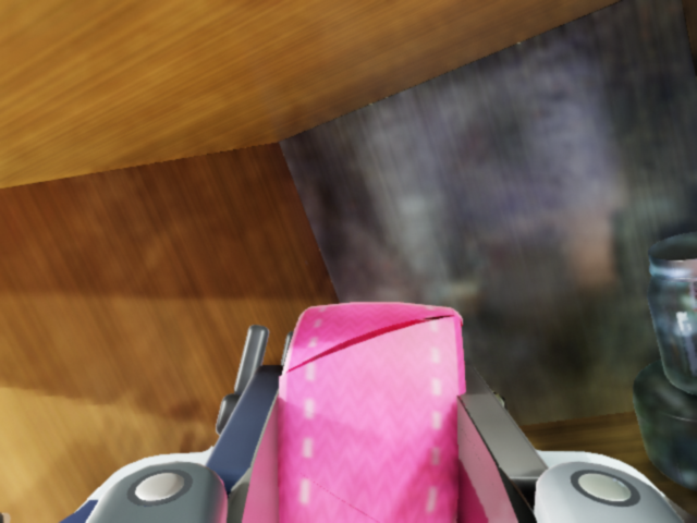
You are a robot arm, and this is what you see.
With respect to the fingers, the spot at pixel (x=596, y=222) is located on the right.
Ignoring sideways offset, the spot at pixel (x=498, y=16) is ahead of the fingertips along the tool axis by 0.153 m.
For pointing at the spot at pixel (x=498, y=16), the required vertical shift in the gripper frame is up.
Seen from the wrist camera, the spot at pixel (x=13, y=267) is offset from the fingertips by 0.140 m to the left.
